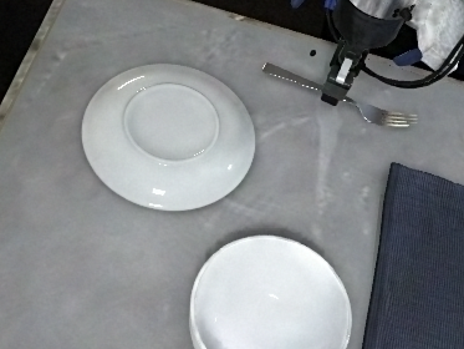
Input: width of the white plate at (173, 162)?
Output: approx. 194 millimetres
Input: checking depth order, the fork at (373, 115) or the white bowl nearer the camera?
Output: the white bowl
